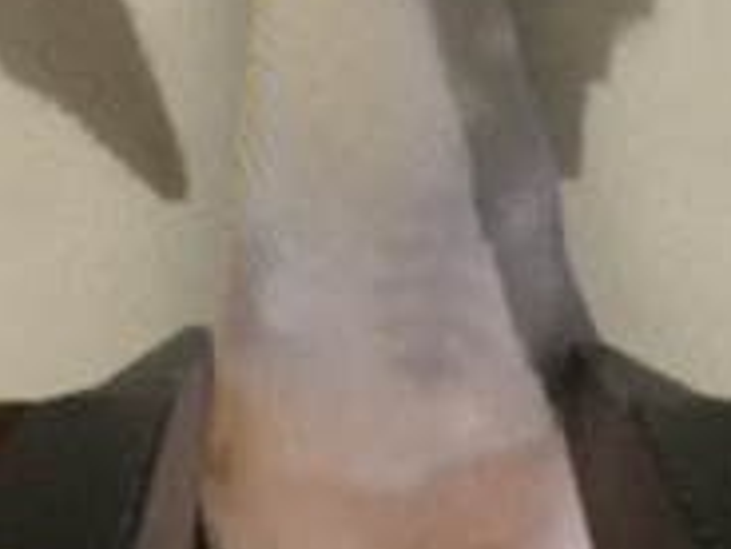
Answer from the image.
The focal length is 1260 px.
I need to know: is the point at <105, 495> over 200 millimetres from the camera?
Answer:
Nope.
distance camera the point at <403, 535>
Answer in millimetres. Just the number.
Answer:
143
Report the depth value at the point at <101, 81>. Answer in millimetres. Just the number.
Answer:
149
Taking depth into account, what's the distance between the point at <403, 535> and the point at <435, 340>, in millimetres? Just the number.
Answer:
25
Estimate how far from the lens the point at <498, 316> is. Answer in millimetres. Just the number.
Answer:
130
